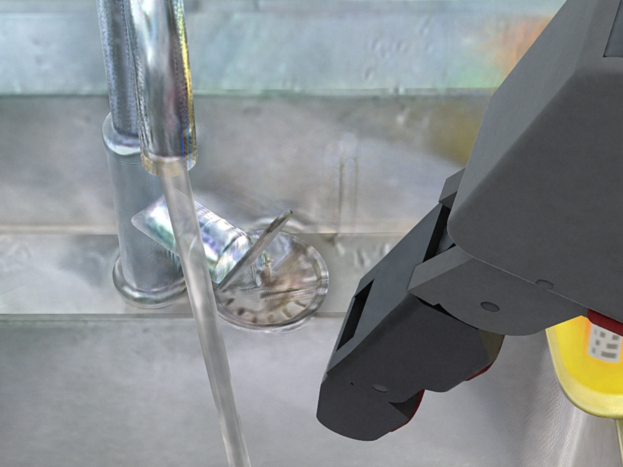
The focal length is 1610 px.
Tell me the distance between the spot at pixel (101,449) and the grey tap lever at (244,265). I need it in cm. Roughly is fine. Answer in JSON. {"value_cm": 25}
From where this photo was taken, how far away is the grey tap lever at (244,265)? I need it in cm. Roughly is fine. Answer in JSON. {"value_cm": 85}
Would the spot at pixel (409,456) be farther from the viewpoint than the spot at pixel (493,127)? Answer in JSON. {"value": true}
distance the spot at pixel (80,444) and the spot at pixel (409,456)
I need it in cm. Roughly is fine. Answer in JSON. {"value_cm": 22}
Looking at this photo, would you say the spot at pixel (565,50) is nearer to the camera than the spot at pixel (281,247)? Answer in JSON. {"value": true}
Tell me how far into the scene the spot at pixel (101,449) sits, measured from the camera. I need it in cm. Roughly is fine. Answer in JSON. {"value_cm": 105}
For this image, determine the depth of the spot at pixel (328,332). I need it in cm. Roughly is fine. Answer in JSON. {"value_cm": 95}
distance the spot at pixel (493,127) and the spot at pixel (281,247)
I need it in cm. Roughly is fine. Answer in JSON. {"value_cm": 55}
